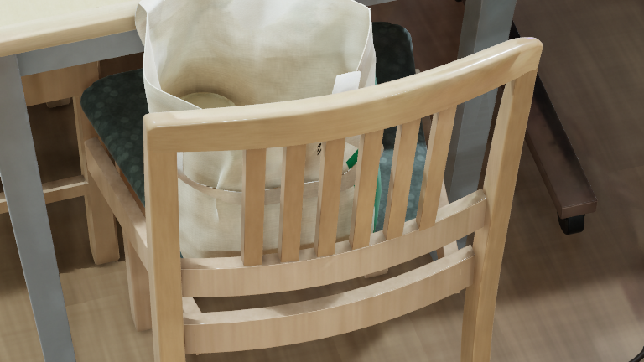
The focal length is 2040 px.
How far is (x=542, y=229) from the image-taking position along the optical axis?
3283mm

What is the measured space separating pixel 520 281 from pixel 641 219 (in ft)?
0.80

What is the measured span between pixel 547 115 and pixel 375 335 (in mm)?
487

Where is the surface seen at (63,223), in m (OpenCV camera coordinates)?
(-0.416, 0.068, 3.287)

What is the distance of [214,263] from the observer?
2.50m

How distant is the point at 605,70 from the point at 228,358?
888mm

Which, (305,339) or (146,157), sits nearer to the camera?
(146,157)

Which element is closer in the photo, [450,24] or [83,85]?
[83,85]

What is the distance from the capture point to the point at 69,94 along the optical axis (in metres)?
2.94

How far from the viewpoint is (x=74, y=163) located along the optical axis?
11.072ft

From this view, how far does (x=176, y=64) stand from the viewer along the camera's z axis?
259.9 cm

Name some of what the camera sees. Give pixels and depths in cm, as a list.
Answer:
- chair [384, 120]: 229.3 cm

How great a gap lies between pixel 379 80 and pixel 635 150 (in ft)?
2.31

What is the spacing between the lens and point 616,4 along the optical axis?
3.64 meters

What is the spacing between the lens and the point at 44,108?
11.354ft

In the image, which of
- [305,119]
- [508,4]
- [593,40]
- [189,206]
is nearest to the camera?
[305,119]

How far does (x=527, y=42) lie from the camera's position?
91.57 inches

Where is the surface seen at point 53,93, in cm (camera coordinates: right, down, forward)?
(-38.5, -12.5, 292.8)
